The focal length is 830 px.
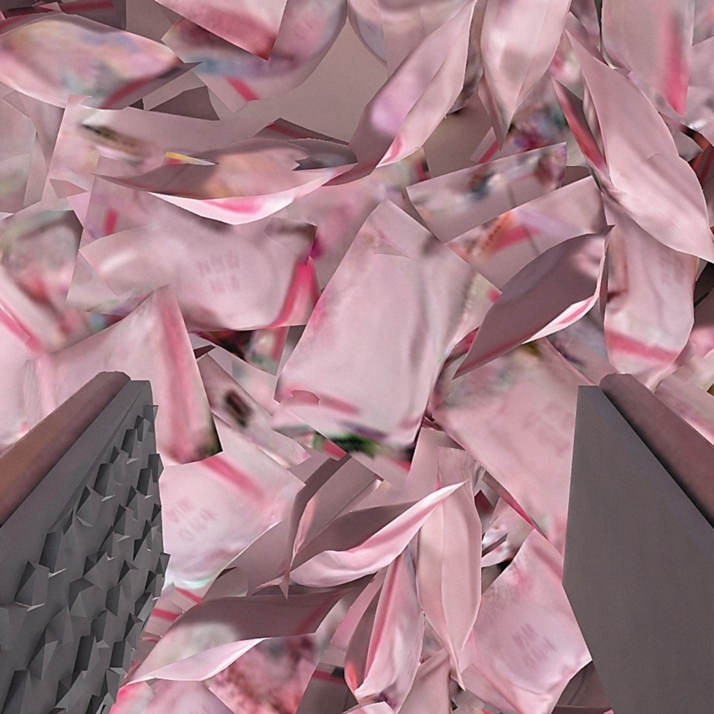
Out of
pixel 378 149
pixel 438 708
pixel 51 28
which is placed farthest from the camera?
pixel 438 708

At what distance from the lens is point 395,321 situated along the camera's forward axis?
0.20 meters

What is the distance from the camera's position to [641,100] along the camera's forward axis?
20.4cm

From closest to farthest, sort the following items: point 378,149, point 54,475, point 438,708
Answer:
point 54,475 < point 378,149 < point 438,708

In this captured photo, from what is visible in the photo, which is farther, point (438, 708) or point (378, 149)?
point (438, 708)

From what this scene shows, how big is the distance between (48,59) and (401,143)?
3.54 inches

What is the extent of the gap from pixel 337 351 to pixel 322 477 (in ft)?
0.12

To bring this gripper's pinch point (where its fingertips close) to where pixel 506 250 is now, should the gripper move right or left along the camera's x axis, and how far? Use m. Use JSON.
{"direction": "right", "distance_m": 0.038}

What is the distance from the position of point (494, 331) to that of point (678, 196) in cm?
5.4

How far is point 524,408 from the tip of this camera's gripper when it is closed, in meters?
0.12

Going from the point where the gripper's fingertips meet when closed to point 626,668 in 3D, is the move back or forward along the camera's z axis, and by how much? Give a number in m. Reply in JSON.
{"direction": "back", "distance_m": 0.021}

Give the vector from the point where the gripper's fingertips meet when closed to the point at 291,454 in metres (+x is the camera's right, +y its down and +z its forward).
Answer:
(-0.019, 0.012, 0.131)

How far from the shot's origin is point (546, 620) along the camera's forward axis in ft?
0.79

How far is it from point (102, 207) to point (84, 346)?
0.117ft

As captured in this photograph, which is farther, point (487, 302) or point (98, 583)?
point (487, 302)

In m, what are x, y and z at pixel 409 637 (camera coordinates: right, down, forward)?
(0.014, 0.076, 0.224)

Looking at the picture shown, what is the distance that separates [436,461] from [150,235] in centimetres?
10.7

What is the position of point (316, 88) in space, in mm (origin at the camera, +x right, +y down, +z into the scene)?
(-11, -73, 225)

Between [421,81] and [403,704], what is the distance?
18.6 cm

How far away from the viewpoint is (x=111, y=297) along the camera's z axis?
0.21m

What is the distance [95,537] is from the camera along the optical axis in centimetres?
7.1

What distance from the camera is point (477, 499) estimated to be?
0.26 metres

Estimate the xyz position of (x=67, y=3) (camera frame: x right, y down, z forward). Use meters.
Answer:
(-0.082, -0.100, 0.234)

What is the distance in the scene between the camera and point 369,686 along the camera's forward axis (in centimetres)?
21.4

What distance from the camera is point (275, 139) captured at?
21.1 cm

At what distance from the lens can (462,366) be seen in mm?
209
